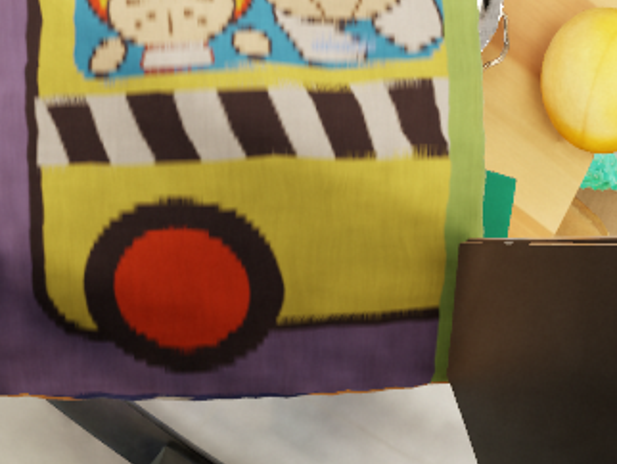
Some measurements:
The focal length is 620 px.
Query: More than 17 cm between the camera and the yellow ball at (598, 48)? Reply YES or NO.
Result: YES
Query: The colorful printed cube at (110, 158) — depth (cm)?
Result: 7.1
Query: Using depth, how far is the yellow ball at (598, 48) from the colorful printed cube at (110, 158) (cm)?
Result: 23.0
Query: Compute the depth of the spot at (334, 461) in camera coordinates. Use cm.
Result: 84.3
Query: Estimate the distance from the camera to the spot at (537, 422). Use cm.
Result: 6.0
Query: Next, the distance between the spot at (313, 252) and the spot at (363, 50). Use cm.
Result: 2.5
